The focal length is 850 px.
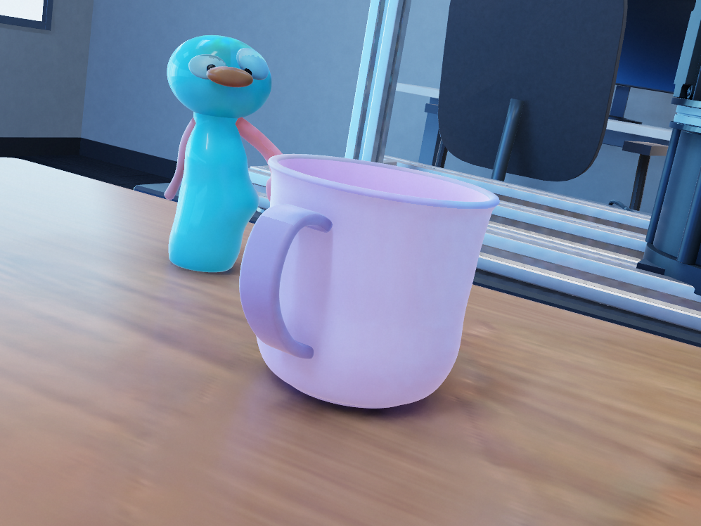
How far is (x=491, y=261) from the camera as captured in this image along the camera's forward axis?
1.410 feet

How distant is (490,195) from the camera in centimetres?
18.8

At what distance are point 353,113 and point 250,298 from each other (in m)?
0.410

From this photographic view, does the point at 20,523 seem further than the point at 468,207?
No

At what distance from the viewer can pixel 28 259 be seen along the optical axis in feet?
0.825

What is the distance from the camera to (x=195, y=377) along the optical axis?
18.6 cm

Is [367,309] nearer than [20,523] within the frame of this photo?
No

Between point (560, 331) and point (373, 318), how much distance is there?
120 mm

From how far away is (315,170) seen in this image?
20.5 centimetres

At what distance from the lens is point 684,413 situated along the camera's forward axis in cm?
21.6

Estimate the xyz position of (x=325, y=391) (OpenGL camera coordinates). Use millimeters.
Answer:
(-5, -27, -178)

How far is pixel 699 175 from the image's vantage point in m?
0.381

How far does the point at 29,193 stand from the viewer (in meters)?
0.342

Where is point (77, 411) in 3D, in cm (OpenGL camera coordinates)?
(-5.1, -2.8, -16.0)

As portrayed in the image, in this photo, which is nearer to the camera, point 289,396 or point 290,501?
point 290,501

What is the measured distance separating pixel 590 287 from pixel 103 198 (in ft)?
0.747

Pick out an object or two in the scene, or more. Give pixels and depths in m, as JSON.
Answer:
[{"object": "purple cup", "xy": [342, 311], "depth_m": 0.171}]
